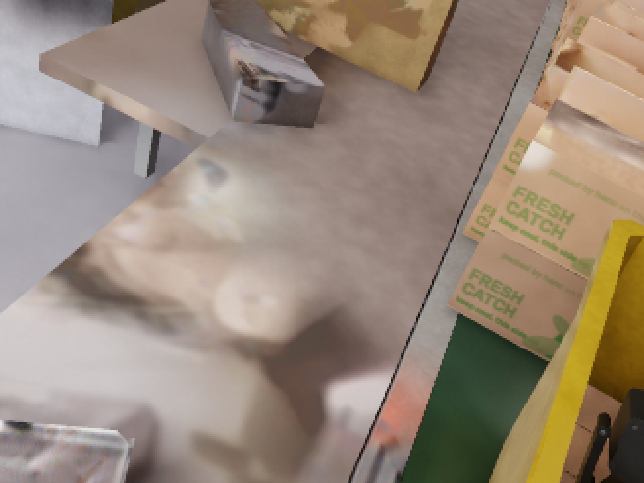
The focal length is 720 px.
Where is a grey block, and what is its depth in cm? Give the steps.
Position in the image: (238, 28)
Opposite edges: (222, 94), (289, 41)
Span in the image = sqrt((289 - 222)**2 + (94 - 41)**2) = 85 px
Physical span ~ 14.8 cm
Depth = focal length * physical span / span in the image = 720 * 14.8 / 85 = 125.4 cm
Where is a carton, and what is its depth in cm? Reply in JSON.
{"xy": [507, 269], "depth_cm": 84.5}
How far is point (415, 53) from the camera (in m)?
1.383
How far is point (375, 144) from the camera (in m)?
1.225
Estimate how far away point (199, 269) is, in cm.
86.9
